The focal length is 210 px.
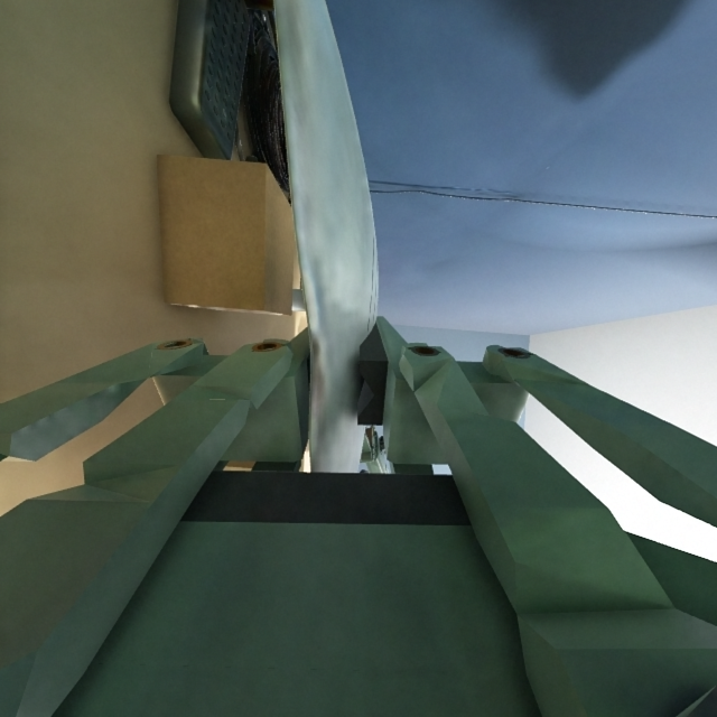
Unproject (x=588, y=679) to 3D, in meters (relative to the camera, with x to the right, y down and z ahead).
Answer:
(0.010, 0.014, 0.009)

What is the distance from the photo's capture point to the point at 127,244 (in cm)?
13.0

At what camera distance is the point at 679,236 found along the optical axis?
2.295 ft

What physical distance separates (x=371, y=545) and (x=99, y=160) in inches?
8.28

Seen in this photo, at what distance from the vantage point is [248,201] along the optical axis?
5.79 inches

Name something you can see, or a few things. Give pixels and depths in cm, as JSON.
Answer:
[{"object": "black remote control", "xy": [196, 74], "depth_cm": 14.7}, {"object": "pale blue-white bag", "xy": [333, 288], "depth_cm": 4.2}, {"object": "small brown carton", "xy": [223, 266], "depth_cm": 15.3}]

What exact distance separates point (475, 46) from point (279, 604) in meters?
0.619

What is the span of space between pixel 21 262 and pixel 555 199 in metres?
0.954

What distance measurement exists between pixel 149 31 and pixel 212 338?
0.669ft

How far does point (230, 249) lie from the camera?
0.498ft

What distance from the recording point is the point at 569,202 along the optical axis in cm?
59.7

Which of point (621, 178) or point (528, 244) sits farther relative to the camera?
point (528, 244)

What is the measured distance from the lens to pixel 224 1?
16.5 cm

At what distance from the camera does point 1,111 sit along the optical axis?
0.083 meters

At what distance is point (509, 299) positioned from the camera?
1399mm

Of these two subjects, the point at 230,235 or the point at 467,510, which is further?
the point at 230,235

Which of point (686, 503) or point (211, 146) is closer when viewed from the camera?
point (686, 503)

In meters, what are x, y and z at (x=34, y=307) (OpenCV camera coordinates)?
(-0.147, -0.023, 0.095)
